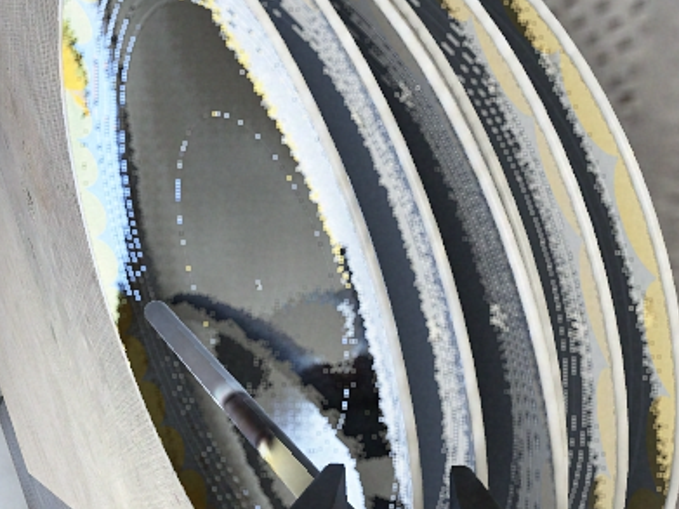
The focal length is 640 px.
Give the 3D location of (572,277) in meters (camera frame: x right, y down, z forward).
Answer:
(0.041, 0.004, 0.110)

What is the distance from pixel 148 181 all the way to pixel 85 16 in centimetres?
5.9

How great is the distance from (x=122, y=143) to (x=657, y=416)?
19.6cm

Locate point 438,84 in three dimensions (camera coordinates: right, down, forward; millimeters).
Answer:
(14, -25, 93)

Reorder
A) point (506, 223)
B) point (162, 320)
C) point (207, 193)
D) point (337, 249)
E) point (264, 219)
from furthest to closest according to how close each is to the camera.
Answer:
point (162, 320) > point (207, 193) > point (264, 219) > point (337, 249) > point (506, 223)

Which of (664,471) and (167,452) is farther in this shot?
(167,452)

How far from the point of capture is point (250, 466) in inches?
8.92

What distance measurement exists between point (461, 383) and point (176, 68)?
128 mm

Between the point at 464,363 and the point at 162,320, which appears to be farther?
the point at 162,320

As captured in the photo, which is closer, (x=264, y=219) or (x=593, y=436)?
(x=593, y=436)

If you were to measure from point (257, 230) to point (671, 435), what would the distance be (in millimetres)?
119

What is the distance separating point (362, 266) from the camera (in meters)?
0.127

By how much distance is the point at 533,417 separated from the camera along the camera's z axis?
0.346 ft

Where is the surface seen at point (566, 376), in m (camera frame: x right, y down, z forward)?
(0.044, 0.024, 0.123)

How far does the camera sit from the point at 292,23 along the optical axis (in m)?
0.133

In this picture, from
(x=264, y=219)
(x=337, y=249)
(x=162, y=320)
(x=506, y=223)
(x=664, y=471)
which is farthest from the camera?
(x=162, y=320)

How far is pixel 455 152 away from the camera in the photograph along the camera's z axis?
105 mm

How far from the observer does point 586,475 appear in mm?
118

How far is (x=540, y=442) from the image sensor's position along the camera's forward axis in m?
0.103

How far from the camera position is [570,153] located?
0.122m

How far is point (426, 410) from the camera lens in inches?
5.43

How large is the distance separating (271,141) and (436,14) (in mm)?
52

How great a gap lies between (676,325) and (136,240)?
0.207 metres
